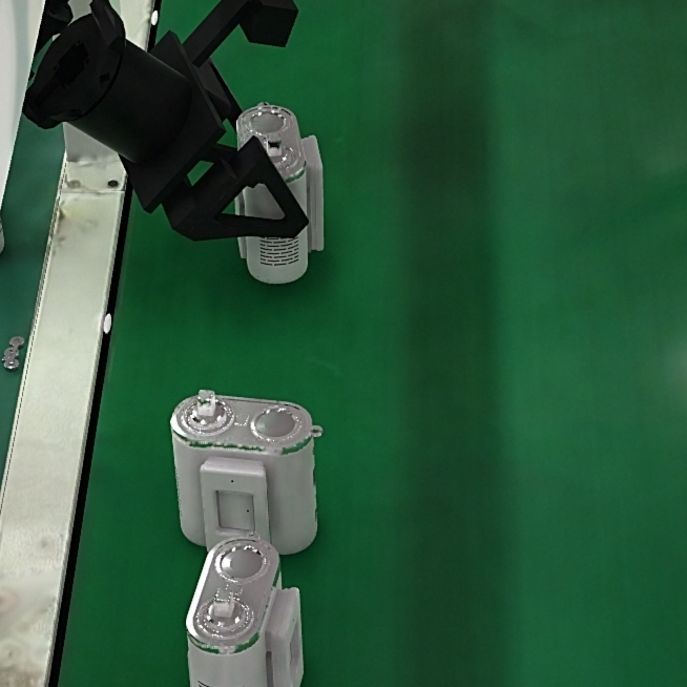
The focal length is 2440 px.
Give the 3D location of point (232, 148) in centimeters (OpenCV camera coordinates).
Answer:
(-6.7, -11.7, 147.2)

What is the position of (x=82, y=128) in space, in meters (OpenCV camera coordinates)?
(-0.145, -0.119, 1.355)

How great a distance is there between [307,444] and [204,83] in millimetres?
252

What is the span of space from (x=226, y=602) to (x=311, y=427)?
0.466 ft

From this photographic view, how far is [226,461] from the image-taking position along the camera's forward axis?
1.25m

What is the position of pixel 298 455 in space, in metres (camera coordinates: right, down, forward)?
(-0.023, 0.057, 1.247)

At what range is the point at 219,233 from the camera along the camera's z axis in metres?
1.39

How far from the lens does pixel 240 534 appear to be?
4.171 feet

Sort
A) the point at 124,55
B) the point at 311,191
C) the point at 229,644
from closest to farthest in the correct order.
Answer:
1. the point at 229,644
2. the point at 124,55
3. the point at 311,191

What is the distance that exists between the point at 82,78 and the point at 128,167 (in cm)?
7.3

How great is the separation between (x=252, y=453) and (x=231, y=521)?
1.85 inches

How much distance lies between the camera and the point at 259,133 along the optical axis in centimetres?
142.9

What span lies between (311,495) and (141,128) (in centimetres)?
23.4

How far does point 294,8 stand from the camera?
134.8cm

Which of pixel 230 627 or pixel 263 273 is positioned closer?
pixel 230 627

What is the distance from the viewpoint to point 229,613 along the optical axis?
1.14m

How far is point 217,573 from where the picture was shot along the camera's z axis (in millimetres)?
1174

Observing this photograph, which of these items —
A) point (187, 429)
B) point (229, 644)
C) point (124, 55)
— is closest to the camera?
point (229, 644)

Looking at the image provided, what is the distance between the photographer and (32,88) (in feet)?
4.48

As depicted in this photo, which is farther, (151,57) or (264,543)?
(151,57)

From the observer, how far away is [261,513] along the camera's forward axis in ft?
4.12
